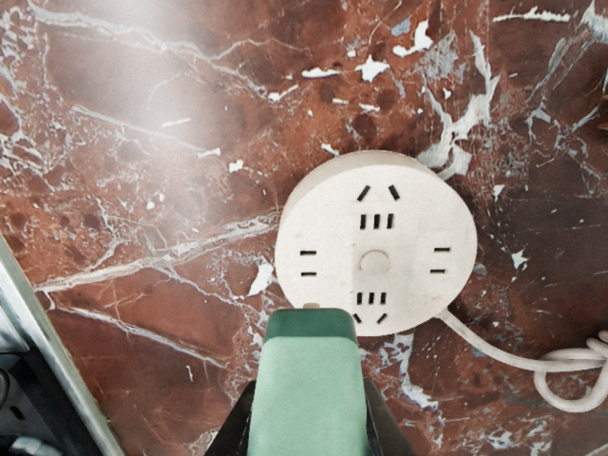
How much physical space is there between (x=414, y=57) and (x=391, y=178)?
5.7 cm

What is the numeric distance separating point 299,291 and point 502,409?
0.21 meters

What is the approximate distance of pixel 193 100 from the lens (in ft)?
0.51

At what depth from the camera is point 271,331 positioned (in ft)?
0.29

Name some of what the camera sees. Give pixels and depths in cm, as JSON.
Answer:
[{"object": "beige round power strip cord", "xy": [465, 332], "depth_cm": 19.6}]

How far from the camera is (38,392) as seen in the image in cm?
22.8

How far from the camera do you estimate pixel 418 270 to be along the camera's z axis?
0.16 m

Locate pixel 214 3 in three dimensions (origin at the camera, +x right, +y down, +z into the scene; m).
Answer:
(-0.039, -0.097, 0.136)

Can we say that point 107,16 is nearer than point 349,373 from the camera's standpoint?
No

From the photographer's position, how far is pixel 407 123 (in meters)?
0.16

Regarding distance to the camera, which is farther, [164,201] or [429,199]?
[164,201]

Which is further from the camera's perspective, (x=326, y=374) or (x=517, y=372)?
(x=517, y=372)

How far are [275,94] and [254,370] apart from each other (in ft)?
0.63

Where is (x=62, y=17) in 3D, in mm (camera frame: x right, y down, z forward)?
(-106, -93, 139)

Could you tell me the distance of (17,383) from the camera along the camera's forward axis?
0.699 feet

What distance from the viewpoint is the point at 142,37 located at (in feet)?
0.47

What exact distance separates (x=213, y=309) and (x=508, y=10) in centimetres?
22.3

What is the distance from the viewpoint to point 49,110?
0.16 m
